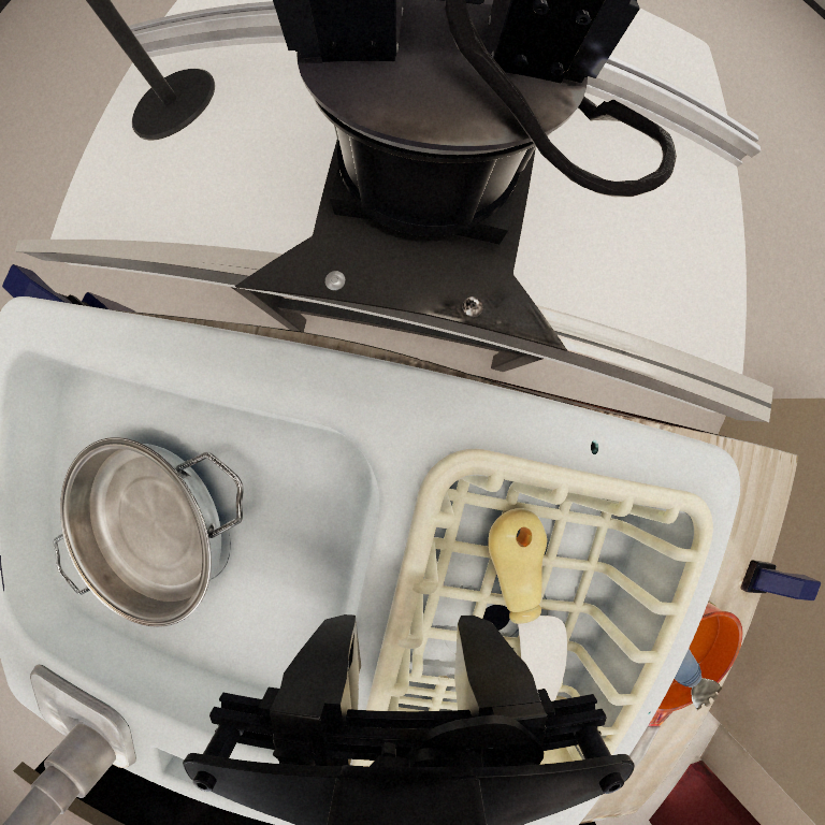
Input: By how much, and which way, is the yellow handled knife off to the side of the gripper, in centimeters?
Output: Right: 5.4 cm.
Input: By how much, and which way, is the yellow dish rack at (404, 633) off to the side of the gripper, in centimeters?
Output: Left: 0.2 cm.
Input: By how much, and which way, is the metal pan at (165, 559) off to the side of the gripper, in centimeters?
Output: Left: 13.8 cm.
Input: By how much, and which way, is the surface at (115, 610) off to the side of the gripper, in centimeters?
Output: Left: 16.1 cm.
Input: By how much, and which way, is the blue handled utensil off to the side of the gripper, in centimeters?
Output: Right: 21.9 cm.
Input: By how much, and which way, is the surface at (144, 337) off to the side of the gripper, in centimeters?
Output: Left: 10.5 cm.
